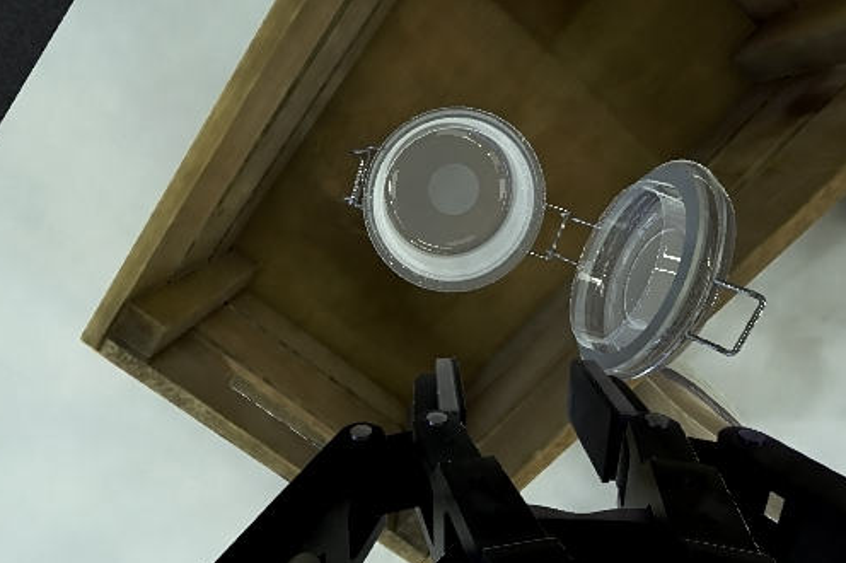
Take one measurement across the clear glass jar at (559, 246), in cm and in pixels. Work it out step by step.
Physical size ≈ 17.8 cm
Edges: (351, 196), (764, 296)
Size in pixels = √((764 - 351)² + (296 - 196)²) = 425 px
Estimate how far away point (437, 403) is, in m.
0.139
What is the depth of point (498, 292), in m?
0.350
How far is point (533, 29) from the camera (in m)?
0.294
